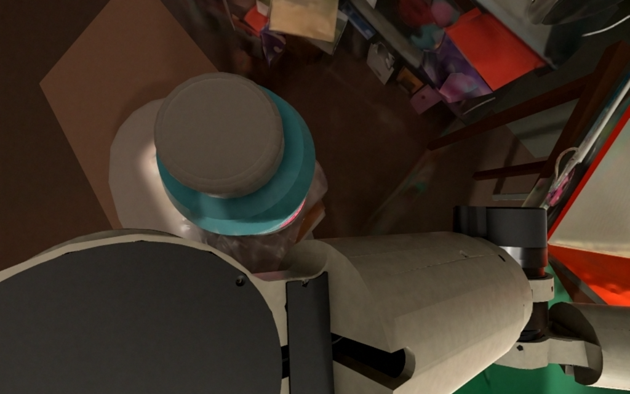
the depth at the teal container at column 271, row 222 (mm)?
229 mm.
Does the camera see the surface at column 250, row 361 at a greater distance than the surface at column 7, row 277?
Yep.
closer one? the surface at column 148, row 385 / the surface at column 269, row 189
The surface at column 148, row 385.
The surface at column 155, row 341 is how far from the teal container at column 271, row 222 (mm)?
145 mm.
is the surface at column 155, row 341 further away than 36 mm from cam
Yep.
